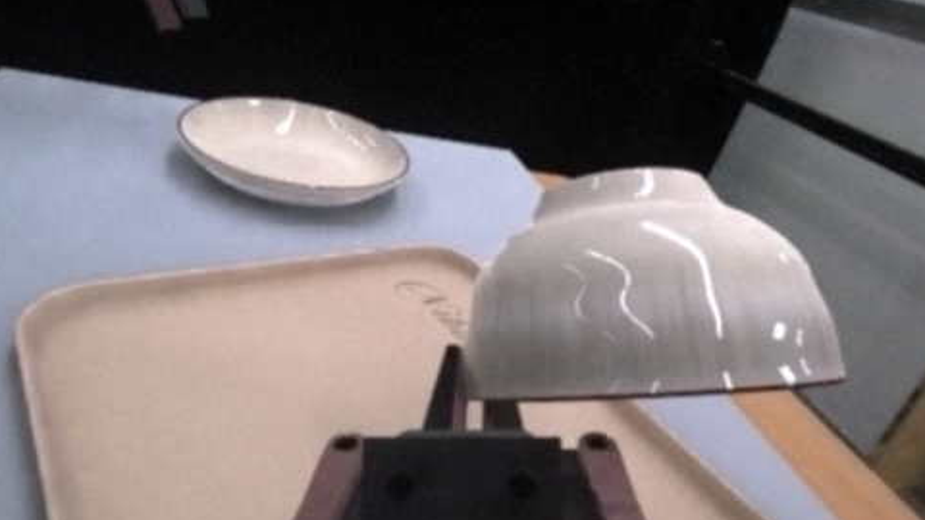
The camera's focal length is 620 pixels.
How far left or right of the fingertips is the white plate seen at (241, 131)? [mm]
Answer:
left: 209mm
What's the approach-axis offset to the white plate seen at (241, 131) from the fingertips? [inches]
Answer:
13.9in
